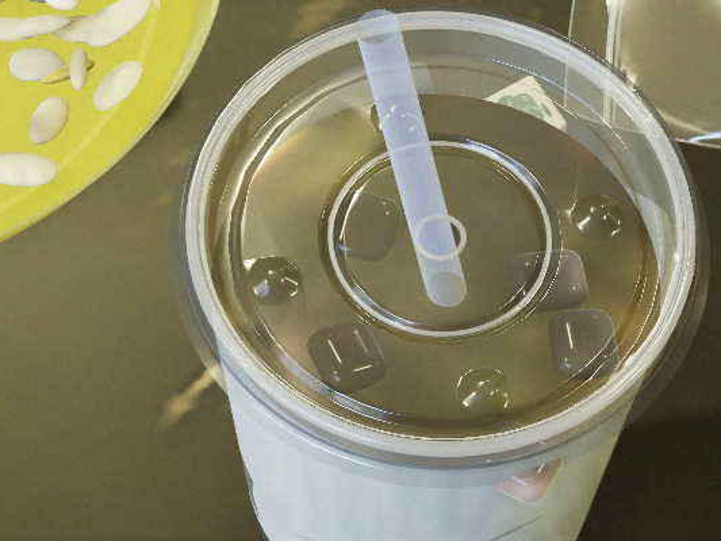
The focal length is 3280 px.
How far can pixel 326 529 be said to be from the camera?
602 mm

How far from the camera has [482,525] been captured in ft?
1.929

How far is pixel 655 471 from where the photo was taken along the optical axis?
721mm

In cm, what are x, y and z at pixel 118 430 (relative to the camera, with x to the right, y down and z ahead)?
(-5.3, 3.5, 72.3)

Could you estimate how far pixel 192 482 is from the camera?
717 mm

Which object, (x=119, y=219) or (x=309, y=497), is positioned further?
(x=119, y=219)

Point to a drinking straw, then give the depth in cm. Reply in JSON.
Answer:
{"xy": [409, 134], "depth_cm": 54.6}

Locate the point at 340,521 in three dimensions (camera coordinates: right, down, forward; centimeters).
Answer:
(-0.4, 4.6, 59.5)

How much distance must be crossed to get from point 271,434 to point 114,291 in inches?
6.57

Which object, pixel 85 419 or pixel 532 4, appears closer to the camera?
pixel 85 419

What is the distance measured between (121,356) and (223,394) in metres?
0.025

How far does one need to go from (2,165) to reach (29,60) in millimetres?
29

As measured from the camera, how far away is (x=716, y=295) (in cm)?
74.2

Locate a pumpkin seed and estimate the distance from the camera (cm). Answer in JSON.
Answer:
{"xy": [43, 167], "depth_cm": 75.0}

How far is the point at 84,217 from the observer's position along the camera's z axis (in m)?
0.749

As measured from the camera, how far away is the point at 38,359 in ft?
2.398

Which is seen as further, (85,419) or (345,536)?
(85,419)

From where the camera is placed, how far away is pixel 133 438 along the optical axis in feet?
2.368

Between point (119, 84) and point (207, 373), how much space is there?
7.3 centimetres
